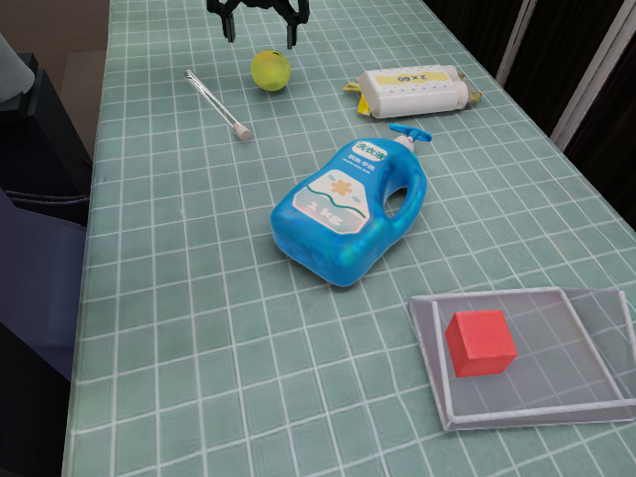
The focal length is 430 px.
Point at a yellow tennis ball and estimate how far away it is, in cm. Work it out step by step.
Location: (276, 66)
Endpoints: (270, 49), (270, 90)
Span in the image = 90 - 49 = 41 px
Real span ≈ 6.5 cm
Distance = focal length * real span / span in the image = 430 * 6.5 / 41 = 68.2 cm
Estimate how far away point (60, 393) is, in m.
0.579
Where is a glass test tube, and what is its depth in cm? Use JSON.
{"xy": [218, 108], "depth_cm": 68.9}
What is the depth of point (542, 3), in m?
1.127
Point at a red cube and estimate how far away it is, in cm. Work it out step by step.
Location: (486, 340)
Endpoints: (477, 310), (484, 375)
Span in the image = sqrt((484 - 477)^2 + (375 - 310)^2) = 65 px
Real span ≈ 6.6 cm
Distance = focal length * real span / span in the image = 430 * 6.6 / 65 = 43.7 cm
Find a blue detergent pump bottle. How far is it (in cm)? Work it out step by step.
Location: (334, 210)
Endpoints: (318, 171), (391, 246)
Span in the image = sqrt((391 - 318)^2 + (246 - 171)^2) = 105 px
Real span ≈ 12.7 cm
Distance = focal length * real span / span in the image = 430 * 12.7 / 105 = 52.0 cm
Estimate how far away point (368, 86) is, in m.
0.716
